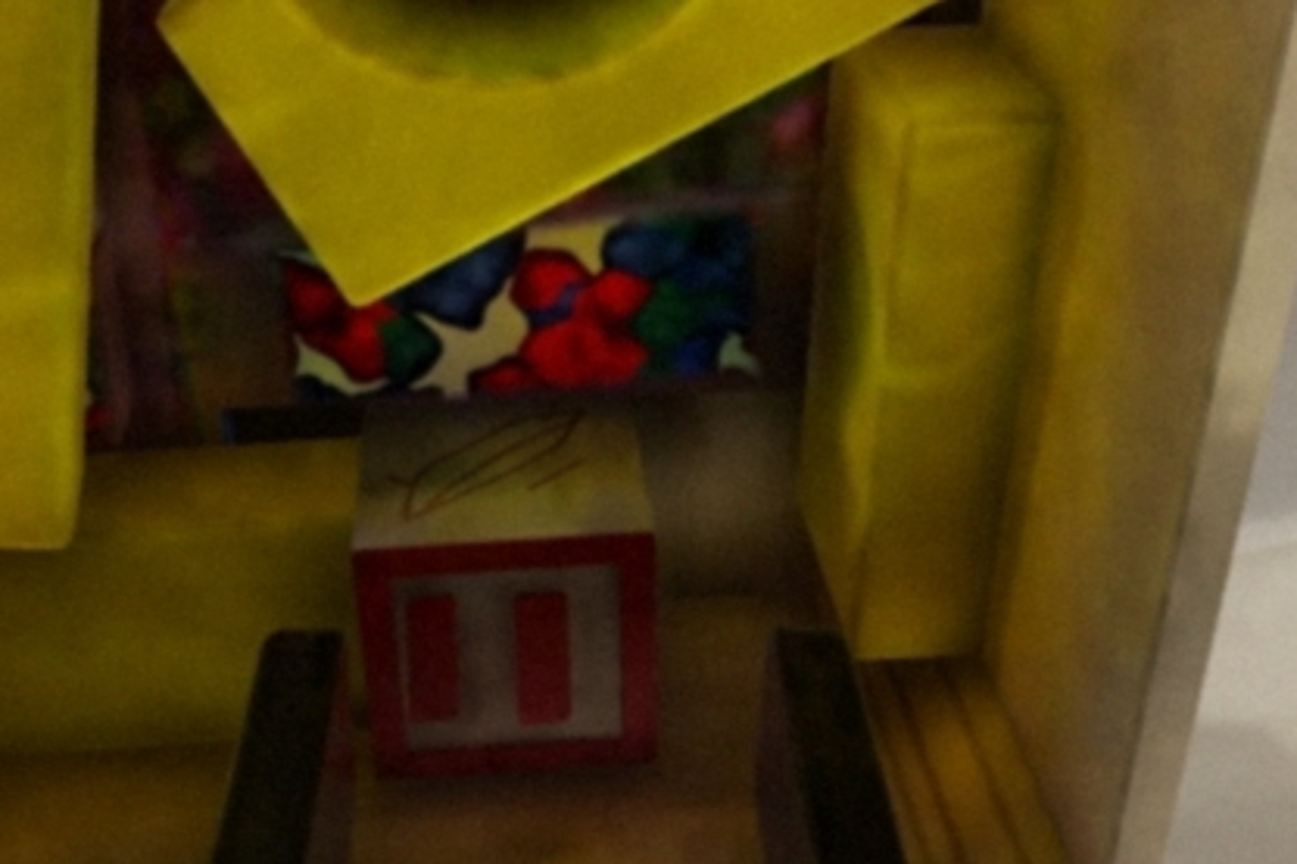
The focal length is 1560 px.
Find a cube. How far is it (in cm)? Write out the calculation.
Pixel: (487, 572)
Opposite edges: (356, 592), (654, 581)
Span in the image = √((654 - 356)² + (592 - 581)²) = 298 px
Physical span ≈ 2.9 cm
Depth = focal length × physical span / span in the image = 1560 × 2.9 / 298 = 15.2 cm
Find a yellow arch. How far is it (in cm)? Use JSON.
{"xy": [385, 148], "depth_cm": 12.5}
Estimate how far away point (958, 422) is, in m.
0.148
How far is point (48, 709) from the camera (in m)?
0.168
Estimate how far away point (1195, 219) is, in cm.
11.1
